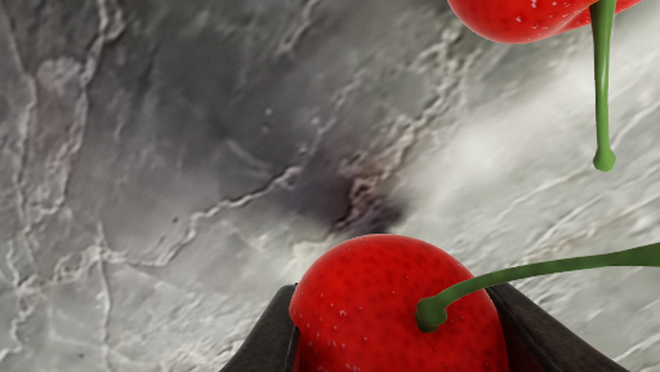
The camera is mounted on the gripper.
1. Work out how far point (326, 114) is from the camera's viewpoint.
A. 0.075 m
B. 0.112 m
B
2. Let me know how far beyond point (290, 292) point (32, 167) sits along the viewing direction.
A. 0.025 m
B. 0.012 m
A
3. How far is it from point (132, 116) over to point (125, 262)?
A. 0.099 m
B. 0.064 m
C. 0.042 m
C
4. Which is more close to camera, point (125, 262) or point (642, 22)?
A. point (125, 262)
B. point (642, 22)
B
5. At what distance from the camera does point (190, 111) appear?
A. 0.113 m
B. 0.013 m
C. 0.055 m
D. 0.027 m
A
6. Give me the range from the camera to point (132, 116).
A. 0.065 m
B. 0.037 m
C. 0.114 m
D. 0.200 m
C
